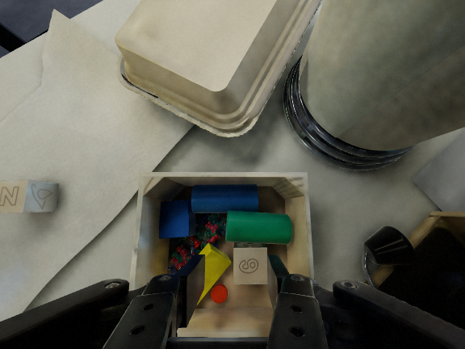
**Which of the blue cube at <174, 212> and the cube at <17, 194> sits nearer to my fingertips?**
Closer one's the blue cube.

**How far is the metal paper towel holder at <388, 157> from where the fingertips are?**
It measures 192 millimetres.

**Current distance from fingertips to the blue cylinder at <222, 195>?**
I'd put it at 65 millimetres.

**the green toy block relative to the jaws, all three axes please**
33 millimetres to the right, 23 millimetres up and 36 millimetres forward from the fingertips.

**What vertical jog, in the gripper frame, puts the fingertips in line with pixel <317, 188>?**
Target offset 57 millimetres up.

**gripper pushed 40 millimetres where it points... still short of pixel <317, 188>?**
yes

